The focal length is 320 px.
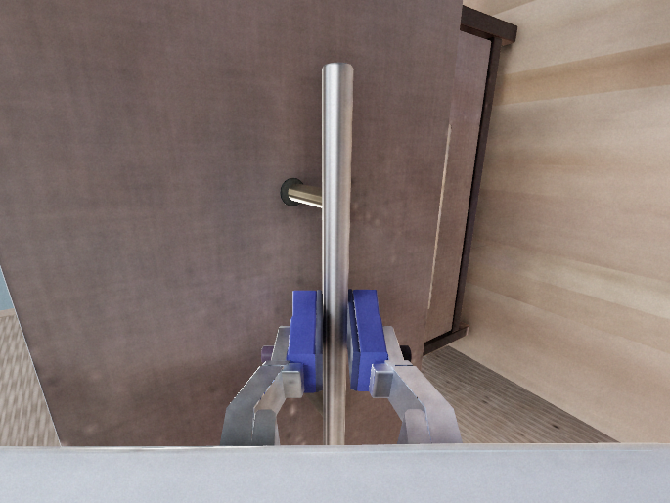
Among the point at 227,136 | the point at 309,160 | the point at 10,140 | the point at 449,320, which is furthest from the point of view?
the point at 449,320

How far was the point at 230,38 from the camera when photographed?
0.110 m

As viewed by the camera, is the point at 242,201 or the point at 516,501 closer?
the point at 516,501

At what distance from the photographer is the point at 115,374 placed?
11.5cm

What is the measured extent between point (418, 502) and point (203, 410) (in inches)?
4.34

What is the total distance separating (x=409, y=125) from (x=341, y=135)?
0.080 meters

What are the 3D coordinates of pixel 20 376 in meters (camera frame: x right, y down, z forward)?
(-0.492, 0.195, 0.478)

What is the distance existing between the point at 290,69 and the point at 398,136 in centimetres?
6.6

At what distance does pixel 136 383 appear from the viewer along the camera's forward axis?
0.394ft

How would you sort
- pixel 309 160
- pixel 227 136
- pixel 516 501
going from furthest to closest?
1. pixel 309 160
2. pixel 227 136
3. pixel 516 501

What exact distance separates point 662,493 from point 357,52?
0.164 meters

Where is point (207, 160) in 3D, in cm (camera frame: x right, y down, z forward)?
(-4.7, -3.3, 11.6)

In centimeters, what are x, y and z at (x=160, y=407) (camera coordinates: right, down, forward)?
(-7.2, 6.4, 12.8)

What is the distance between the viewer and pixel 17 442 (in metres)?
0.400

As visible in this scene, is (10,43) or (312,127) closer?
(10,43)

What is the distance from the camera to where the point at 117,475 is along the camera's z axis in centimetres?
6.4

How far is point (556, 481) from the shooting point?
0.217 feet

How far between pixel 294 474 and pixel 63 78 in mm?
120

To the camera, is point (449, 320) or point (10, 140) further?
point (449, 320)

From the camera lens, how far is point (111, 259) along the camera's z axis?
0.346 feet

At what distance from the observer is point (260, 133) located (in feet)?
0.408

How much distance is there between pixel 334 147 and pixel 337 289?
50mm

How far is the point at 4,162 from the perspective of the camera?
8.5cm
